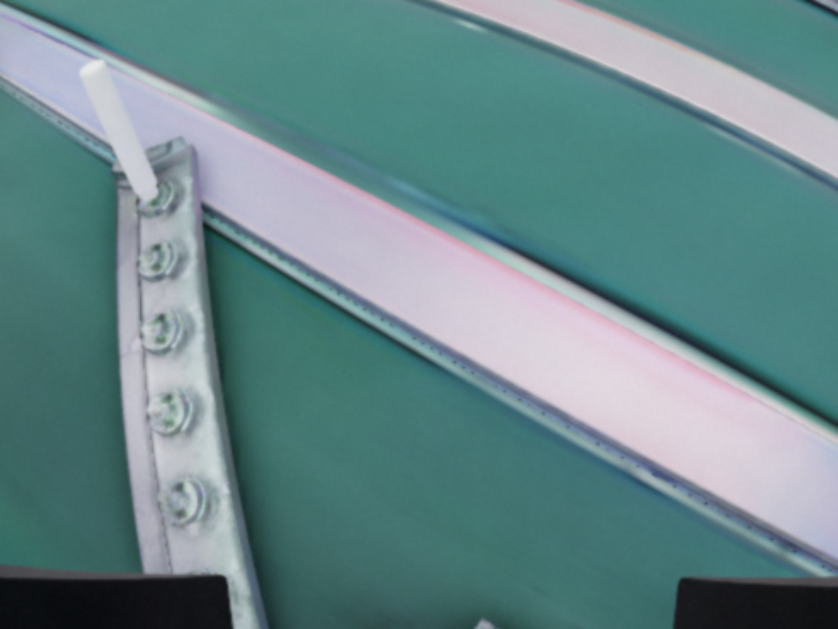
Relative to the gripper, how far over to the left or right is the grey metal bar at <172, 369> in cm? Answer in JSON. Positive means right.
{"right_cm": -10.3}
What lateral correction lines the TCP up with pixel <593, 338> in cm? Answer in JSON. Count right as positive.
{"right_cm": 4.8}
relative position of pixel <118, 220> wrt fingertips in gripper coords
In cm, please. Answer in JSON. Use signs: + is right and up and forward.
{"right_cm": -14.7, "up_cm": 8.7, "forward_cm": 15.5}
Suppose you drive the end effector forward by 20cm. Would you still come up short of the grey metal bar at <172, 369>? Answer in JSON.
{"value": false}
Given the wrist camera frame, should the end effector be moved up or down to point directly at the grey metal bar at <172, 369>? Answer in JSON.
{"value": "up"}
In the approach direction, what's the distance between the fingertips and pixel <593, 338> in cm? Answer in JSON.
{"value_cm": 13.6}
